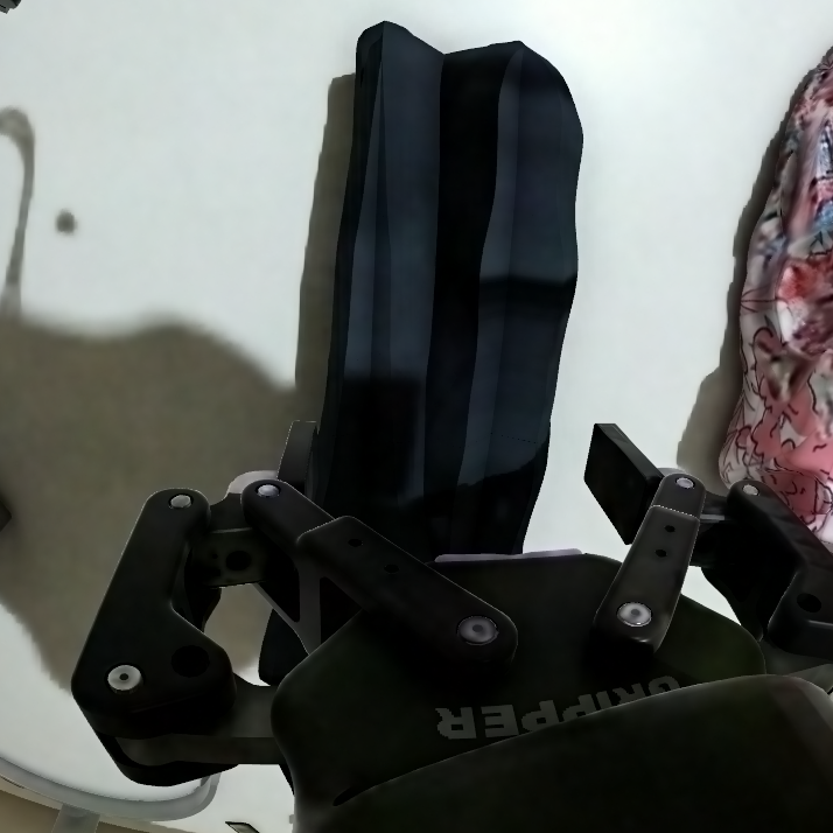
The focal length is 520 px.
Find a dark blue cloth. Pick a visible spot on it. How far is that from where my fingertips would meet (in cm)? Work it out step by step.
Where the fingertips would meet: at (453, 434), depth ~ 16.7 cm
Dark blue cloth: at (498, 158), depth ~ 13.7 cm
Ahead = object depth - fingertip depth = 13.7 - 16.7 = -3.0 cm
Right of the fingertips ~ 0.9 cm
Down from the fingertips ~ -8.2 cm
Total distance = sqrt(ahead**2 + right**2 + down**2) = sqrt((-3.0)**2 + 0.9**2 + (-8.2)**2) = 8.8 cm
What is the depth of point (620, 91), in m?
0.168
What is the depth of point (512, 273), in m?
0.155
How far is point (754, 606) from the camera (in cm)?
8.6
